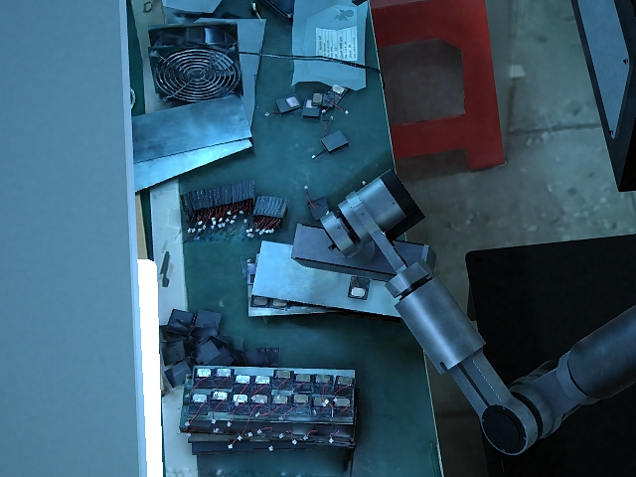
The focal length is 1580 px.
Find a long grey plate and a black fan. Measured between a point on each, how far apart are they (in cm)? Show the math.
Long grey plate: pixel (234, 123), depth ~ 219.3 cm
Black fan: pixel (190, 65), depth ~ 217.5 cm
Offset in the image plane ~ 9.9 cm
Depth offset = 219.3 - 217.5 = 1.8 cm
Straight-line distance = sqrt(offset in the image plane**2 + depth offset**2) = sqrt(9.9**2 + 1.8**2) = 10.1 cm
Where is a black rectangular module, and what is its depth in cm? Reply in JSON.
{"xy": [299, 400], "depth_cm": 190.6}
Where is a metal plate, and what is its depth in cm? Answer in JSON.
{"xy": [265, 307], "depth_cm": 203.2}
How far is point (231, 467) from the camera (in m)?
1.933
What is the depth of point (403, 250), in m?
1.848
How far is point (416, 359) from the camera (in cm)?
200.6
